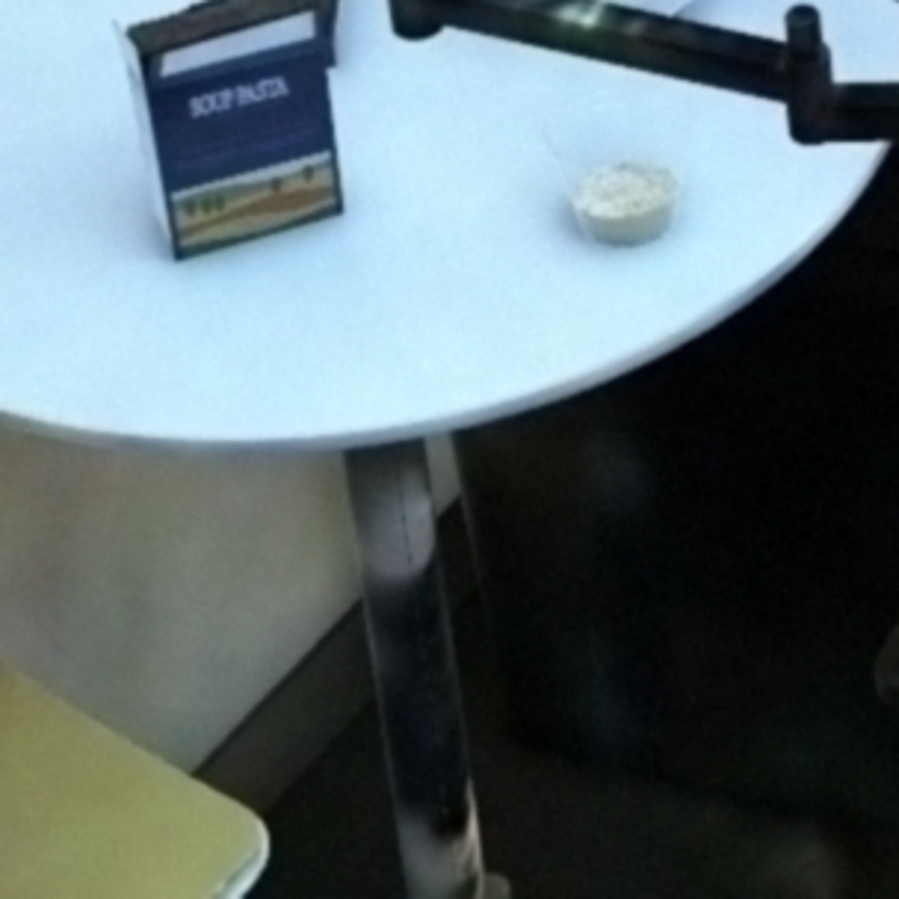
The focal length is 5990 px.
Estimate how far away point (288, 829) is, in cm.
471.9
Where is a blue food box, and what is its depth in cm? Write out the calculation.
Pixel: (255, 113)
Opposite edges: (142, 142), (327, 89)
Apparent size = √((327 - 142)² + (142 - 89)²) = 192 px
Real size ≈ 11.5 cm
Distance = focal length · real size / apparent size = 5990 · 11.5 / 192 = 358.8 cm
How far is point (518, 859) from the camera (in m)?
4.68
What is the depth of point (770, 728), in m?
4.66
